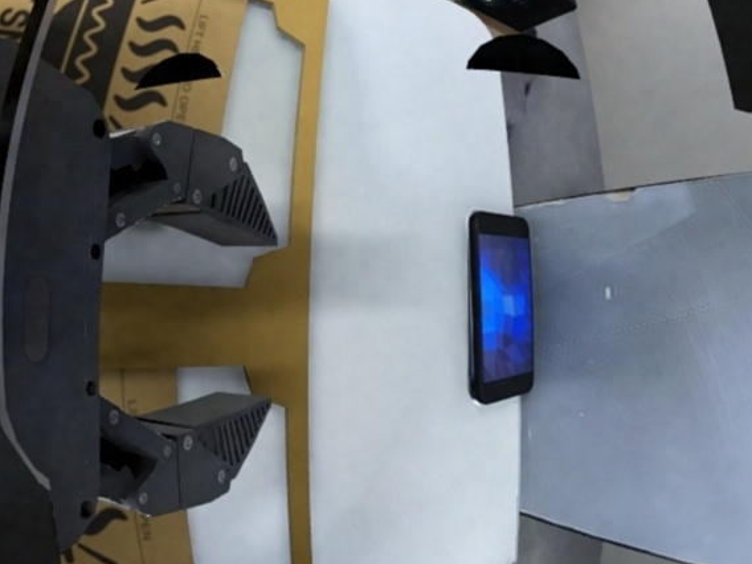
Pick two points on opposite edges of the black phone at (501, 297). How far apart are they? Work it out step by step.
Real size ≈ 17.0 cm
Endpoints: (498, 213), (505, 399)
Apparent size = √((505 − 498)² + (399 − 213)²) = 186 px
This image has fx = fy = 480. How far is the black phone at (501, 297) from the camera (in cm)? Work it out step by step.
Distance = focal length × real size ÷ apparent size = 480 × 17.0 ÷ 186 = 43.9 cm
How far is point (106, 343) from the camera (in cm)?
22.3
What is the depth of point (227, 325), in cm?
26.8
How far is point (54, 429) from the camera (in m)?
0.062
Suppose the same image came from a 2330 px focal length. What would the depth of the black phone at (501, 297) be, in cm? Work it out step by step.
Distance = focal length × real size ÷ apparent size = 2330 × 17.0 ÷ 186 = 213.0 cm
